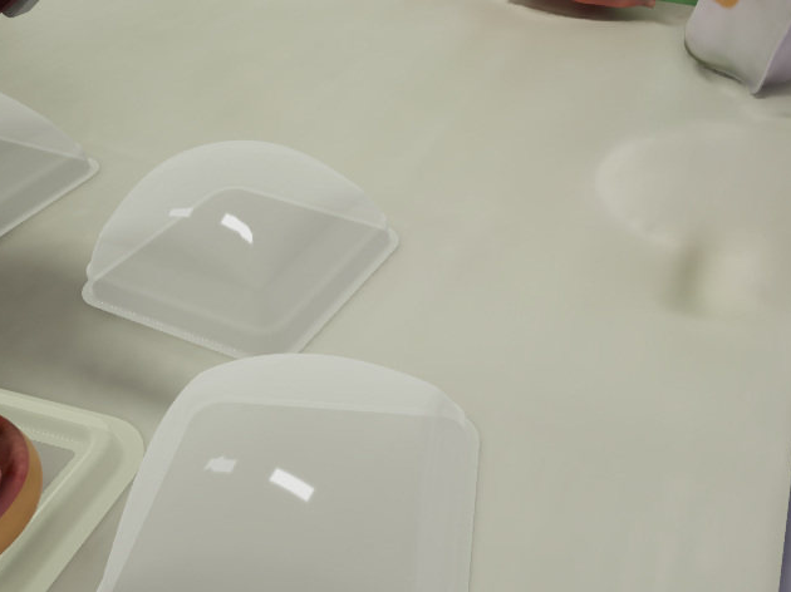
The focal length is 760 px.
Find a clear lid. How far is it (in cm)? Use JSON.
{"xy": [247, 555], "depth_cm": 12.5}
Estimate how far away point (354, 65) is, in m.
0.341
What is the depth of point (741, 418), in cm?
18.8
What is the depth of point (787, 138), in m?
0.299
